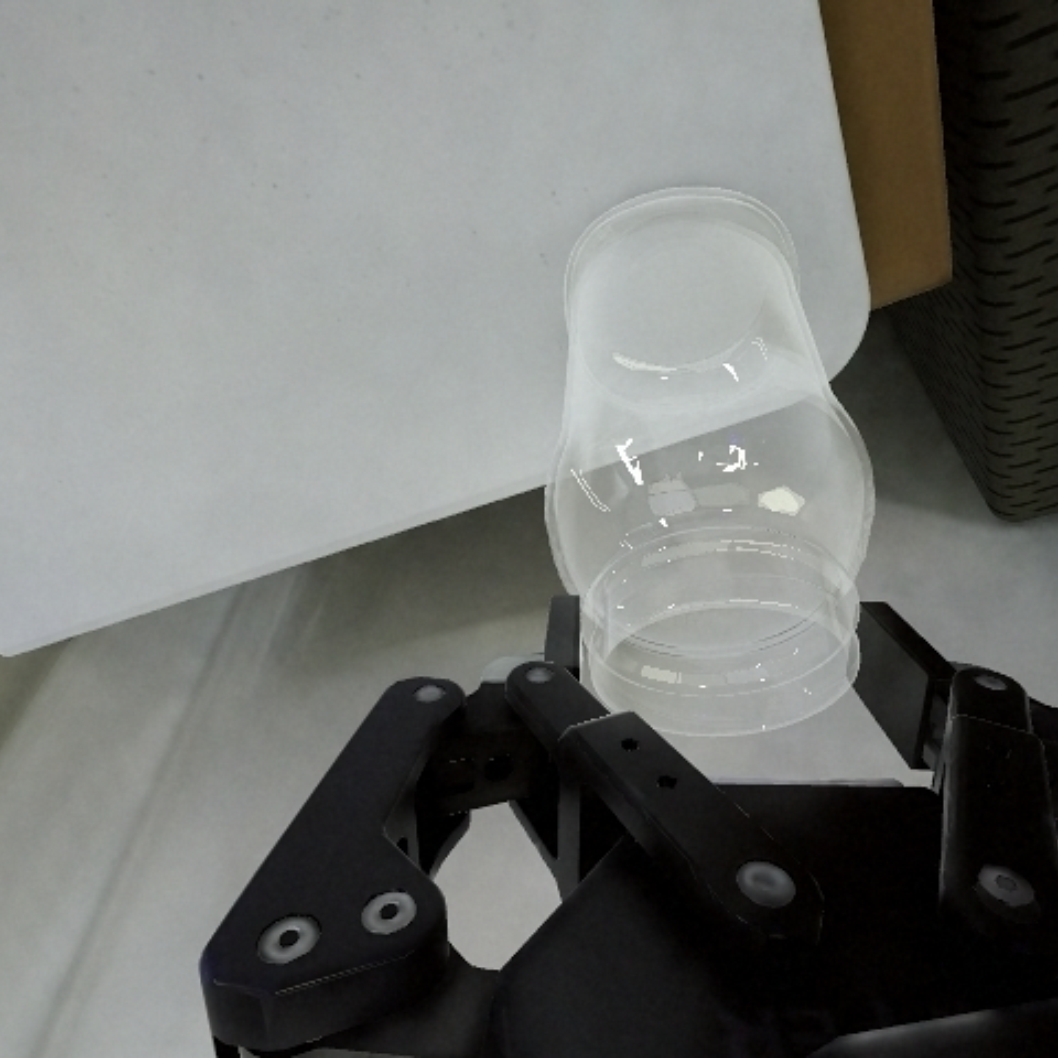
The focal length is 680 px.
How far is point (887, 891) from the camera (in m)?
0.079
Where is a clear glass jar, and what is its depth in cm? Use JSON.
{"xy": [717, 576], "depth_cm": 13.3}
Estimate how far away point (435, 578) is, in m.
0.667
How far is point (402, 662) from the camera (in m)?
0.612
